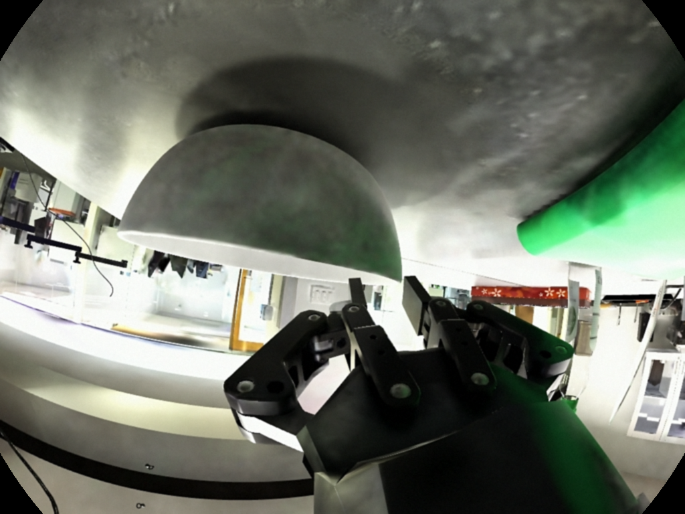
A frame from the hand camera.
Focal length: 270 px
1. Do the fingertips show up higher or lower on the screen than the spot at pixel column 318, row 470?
higher
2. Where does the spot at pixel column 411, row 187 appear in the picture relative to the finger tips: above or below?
above
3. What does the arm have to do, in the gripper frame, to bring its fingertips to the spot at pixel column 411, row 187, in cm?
2.5 right, then 6.3 up, then 3.0 forward
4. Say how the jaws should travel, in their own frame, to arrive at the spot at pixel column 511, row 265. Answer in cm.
27.3 right, then 6.8 down, then 20.8 forward
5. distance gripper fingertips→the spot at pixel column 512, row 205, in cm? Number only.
11.9
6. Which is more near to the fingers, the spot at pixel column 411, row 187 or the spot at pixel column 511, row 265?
spot at pixel column 411, row 187
